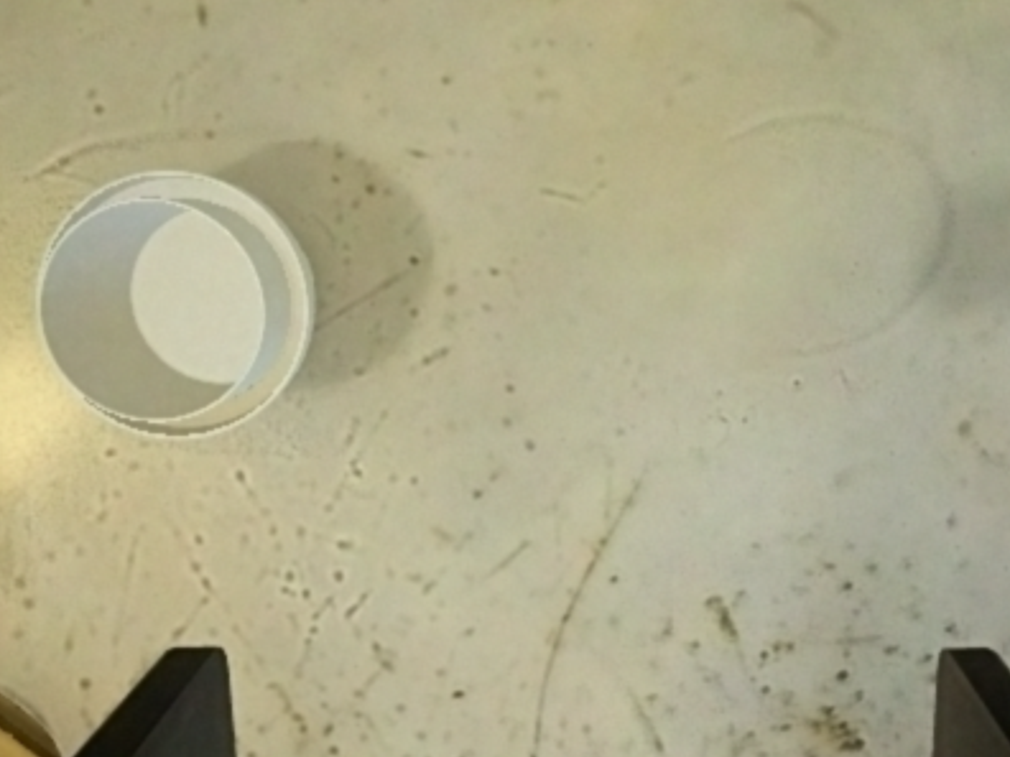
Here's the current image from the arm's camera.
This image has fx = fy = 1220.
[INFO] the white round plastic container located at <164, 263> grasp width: 69 millimetres.
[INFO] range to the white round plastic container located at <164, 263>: 374 millimetres.
